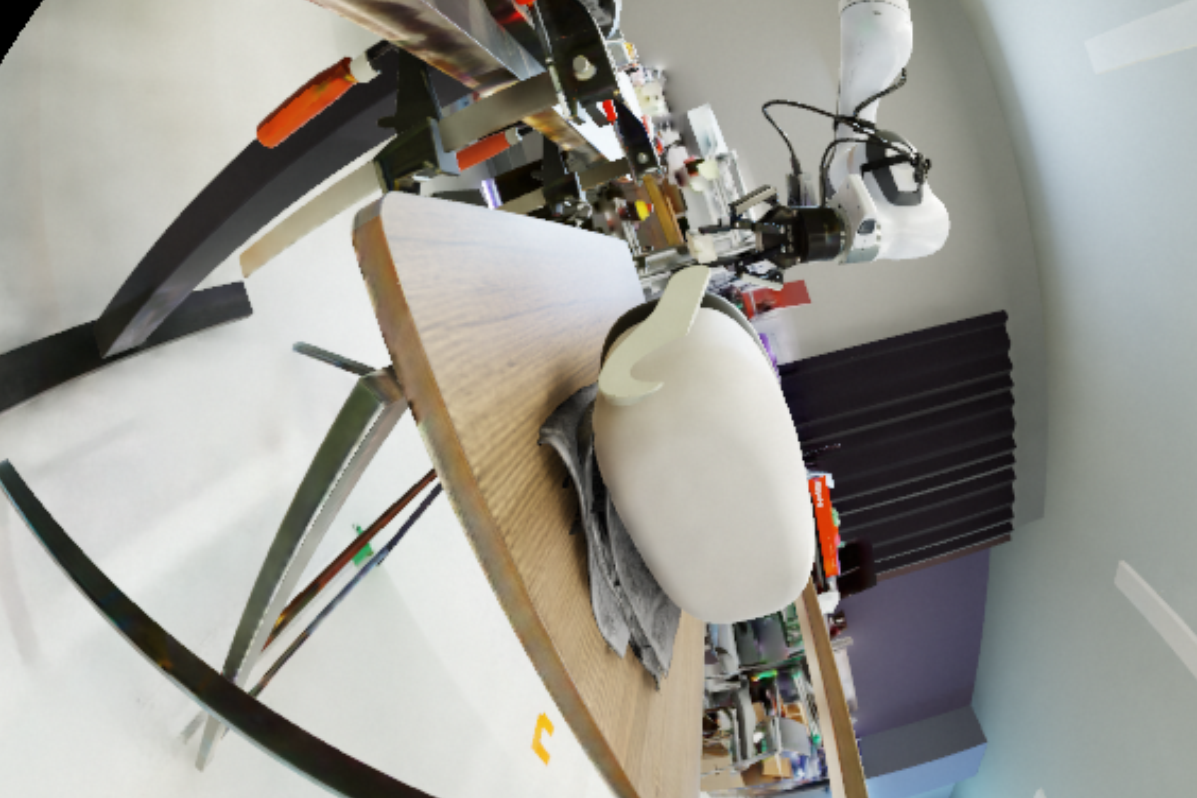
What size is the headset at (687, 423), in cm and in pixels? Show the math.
Actual size ≈ 19.7 cm
Endpoints: (645, 301), (756, 617)
Size in pixels = √((756 − 645)² + (617 − 301)²) = 335 px
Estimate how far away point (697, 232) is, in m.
0.590
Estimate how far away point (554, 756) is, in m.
1.439
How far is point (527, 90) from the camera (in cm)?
20.0
